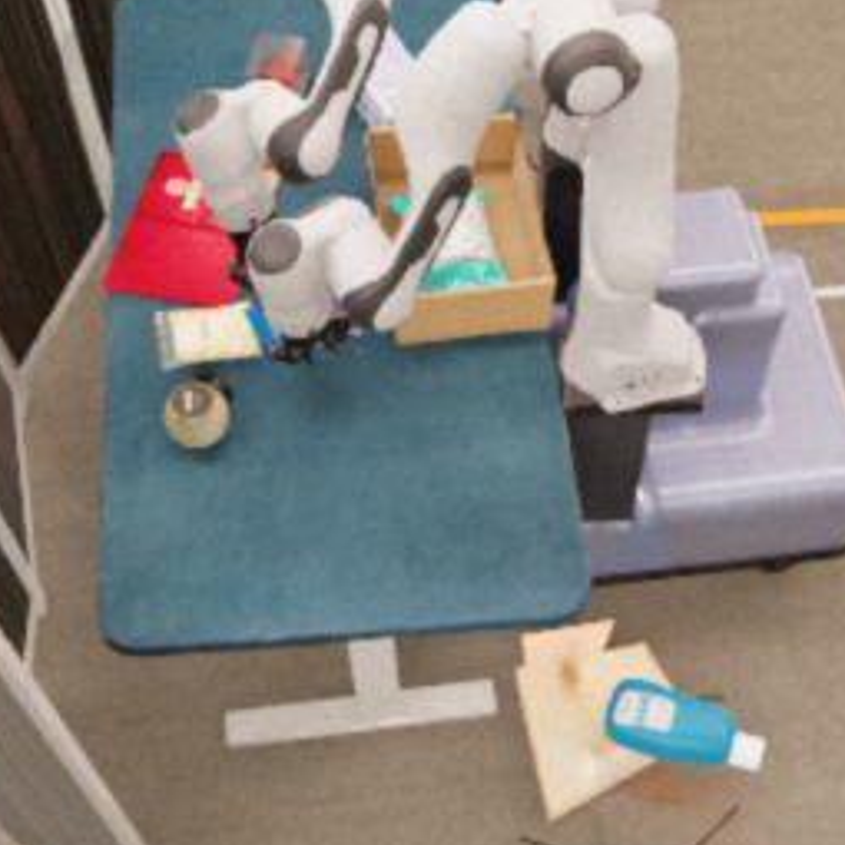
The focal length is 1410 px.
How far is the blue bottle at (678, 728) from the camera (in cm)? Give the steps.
Real size ≈ 29.7 cm
Edge pixels: (606, 704), (761, 756)
Size in pixels = sqrt((761 - 606)^2 + (756 - 704)^2) = 163 px
Distance = focal length * real size / size in pixels = 1410 * 29.7 / 163 = 256.9 cm
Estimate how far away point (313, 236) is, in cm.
175.9
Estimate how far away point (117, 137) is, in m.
2.459
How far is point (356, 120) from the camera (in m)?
2.482
